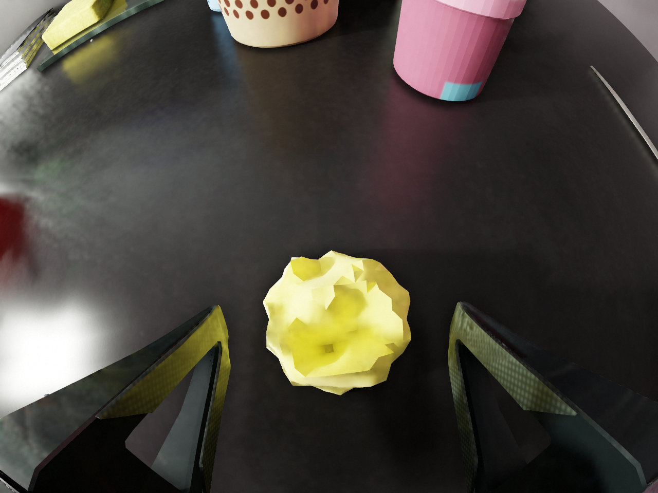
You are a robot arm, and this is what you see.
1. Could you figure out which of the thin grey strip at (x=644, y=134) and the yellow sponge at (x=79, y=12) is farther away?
yellow sponge
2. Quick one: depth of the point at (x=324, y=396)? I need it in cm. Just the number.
11.4
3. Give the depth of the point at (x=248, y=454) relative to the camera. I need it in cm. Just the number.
10.6
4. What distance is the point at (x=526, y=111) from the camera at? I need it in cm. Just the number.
15.9
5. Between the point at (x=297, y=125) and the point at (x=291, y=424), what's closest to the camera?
point at (x=291, y=424)
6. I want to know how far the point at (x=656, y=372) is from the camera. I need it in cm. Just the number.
10.2
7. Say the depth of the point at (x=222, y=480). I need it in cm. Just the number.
10.2
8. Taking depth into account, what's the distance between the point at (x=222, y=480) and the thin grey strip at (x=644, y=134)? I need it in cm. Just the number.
37.1
